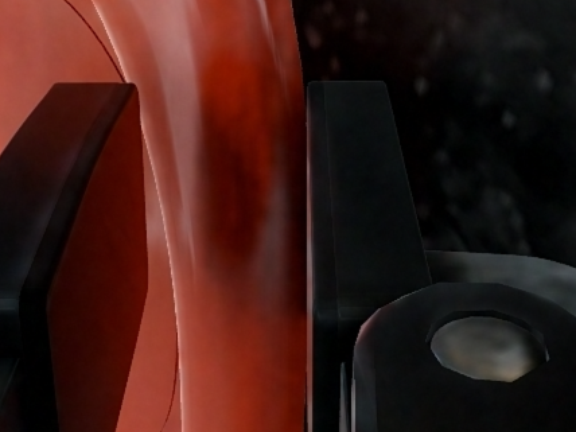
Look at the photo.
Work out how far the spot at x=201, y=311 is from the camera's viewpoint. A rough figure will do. 10cm.
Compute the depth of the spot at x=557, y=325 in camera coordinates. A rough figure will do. 5cm.
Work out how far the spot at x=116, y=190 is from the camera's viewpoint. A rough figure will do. 8cm.
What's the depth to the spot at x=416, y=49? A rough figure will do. 9cm.
